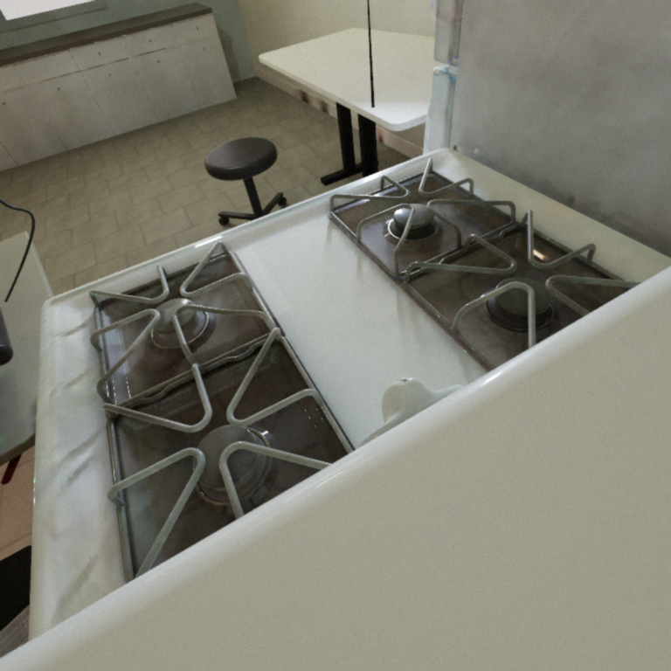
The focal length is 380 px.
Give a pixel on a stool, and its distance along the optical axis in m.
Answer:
(234, 172), 1.781 m

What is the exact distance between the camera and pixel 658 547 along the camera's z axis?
63 mm

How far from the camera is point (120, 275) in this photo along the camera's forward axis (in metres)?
0.59

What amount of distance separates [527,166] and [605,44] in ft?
0.61

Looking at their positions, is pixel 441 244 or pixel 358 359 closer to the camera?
pixel 358 359

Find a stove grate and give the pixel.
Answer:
[334,197]

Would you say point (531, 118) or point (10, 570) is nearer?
point (10, 570)

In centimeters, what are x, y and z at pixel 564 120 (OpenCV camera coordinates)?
(32.9, -30.9, 54.2)

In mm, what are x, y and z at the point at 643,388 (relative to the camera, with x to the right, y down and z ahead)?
(66, 11, 81)

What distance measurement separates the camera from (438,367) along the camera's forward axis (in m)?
0.42

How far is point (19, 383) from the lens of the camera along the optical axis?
2.951 ft

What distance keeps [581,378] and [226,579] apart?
8.4cm

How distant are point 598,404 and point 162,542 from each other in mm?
331

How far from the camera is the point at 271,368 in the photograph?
1.554ft

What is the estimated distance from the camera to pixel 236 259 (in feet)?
1.97

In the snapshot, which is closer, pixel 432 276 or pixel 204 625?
pixel 204 625

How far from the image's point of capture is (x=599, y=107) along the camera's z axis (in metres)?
0.49

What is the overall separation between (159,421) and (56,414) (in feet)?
0.50

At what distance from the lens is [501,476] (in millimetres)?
73
